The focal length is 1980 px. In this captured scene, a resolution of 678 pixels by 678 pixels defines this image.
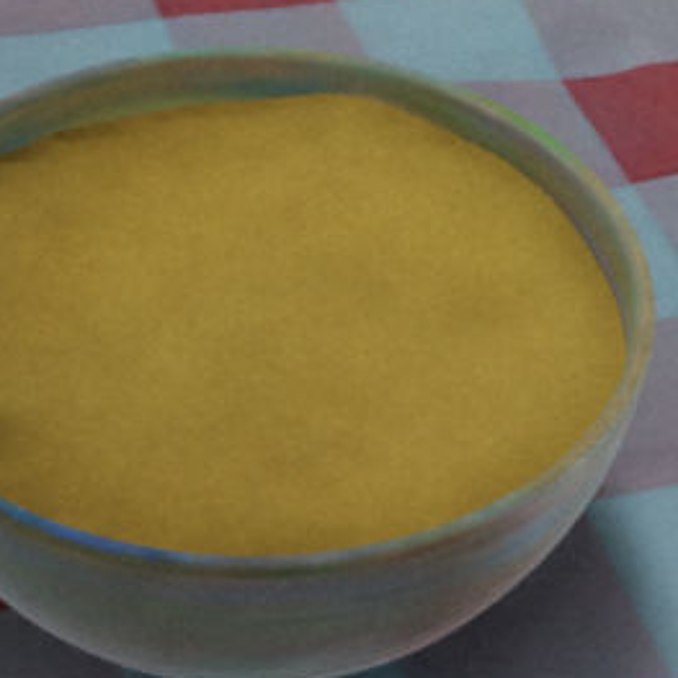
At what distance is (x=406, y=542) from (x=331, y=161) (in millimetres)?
88

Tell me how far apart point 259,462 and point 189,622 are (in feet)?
0.09

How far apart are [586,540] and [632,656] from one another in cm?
2.6

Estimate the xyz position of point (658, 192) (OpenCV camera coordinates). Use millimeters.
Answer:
(64, -29, 393)

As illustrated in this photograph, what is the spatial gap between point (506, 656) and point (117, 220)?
0.09m

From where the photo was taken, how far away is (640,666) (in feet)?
0.99

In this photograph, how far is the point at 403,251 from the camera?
0.30 metres

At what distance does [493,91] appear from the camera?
417 millimetres

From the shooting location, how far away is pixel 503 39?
43.3 centimetres

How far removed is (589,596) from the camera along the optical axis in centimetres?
31.2

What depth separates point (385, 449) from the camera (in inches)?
10.77

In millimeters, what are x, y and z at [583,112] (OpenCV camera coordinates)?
(52, -48, 416)

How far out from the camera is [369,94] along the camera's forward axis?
330 millimetres

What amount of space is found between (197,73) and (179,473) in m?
0.09

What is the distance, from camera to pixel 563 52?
0.43 meters

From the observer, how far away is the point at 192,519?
261mm

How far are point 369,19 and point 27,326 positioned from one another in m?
0.17

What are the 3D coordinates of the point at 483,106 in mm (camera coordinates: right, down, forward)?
(23, -38, 320)
